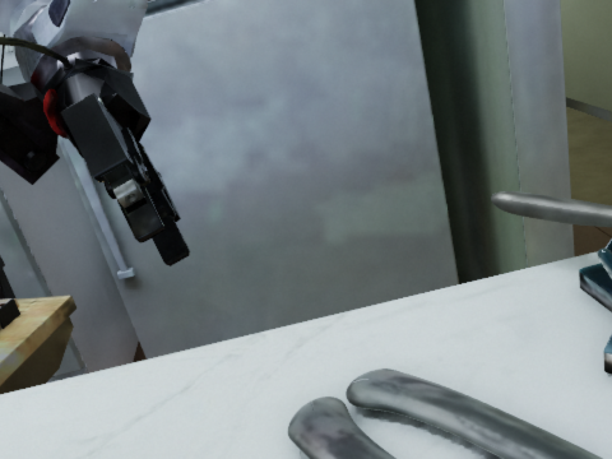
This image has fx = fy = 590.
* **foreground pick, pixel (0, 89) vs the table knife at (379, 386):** the table knife at (379, 386)
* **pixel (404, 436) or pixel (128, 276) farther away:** pixel (128, 276)
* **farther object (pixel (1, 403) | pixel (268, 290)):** pixel (268, 290)
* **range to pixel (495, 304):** 25.1 centimeters
